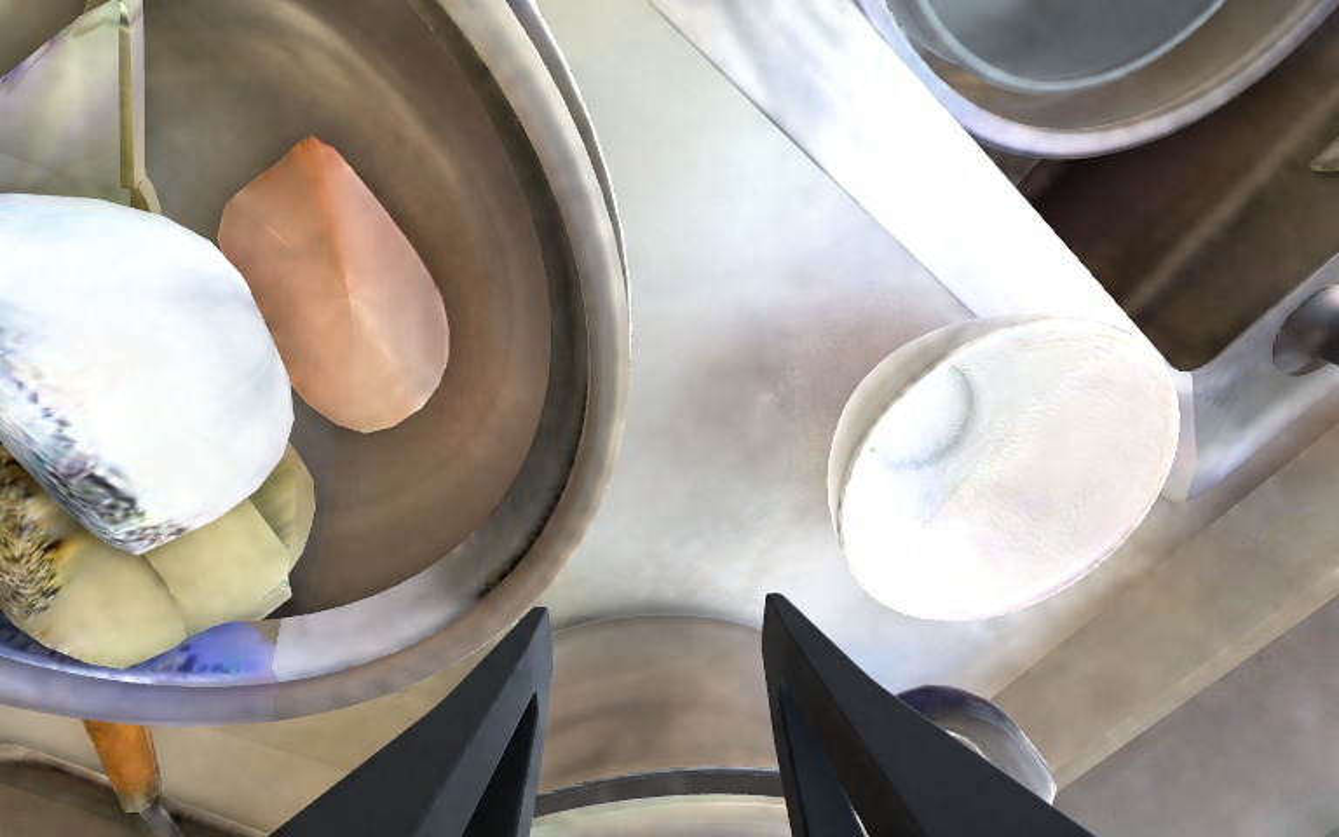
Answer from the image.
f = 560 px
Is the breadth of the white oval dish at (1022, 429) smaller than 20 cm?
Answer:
yes
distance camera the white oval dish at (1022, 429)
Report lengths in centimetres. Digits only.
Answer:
26.5
